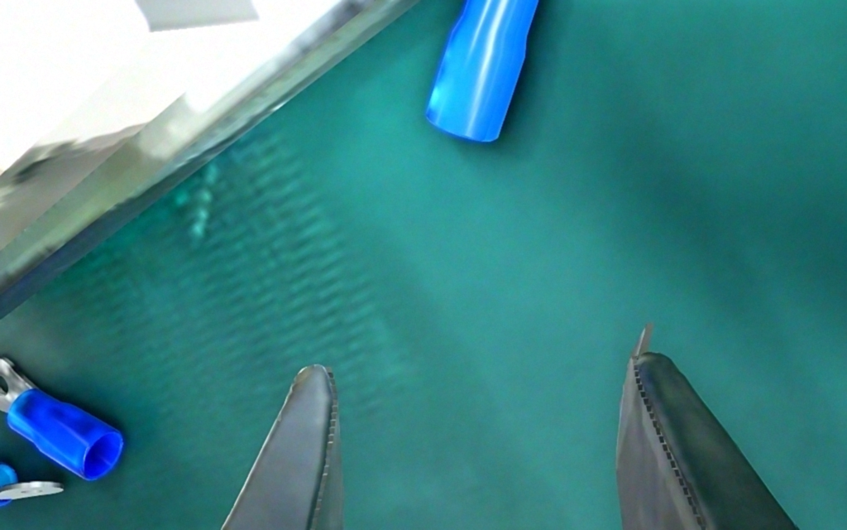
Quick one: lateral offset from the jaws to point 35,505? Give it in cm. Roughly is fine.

left 10

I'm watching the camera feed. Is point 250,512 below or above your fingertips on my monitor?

below

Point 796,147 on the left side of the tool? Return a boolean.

false

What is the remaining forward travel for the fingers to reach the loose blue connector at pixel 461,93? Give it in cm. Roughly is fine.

6

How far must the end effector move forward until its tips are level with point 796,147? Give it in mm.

44

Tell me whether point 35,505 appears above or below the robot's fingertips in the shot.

below

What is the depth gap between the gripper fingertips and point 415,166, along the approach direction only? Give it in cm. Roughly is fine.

6

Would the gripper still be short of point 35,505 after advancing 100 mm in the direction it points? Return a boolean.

false

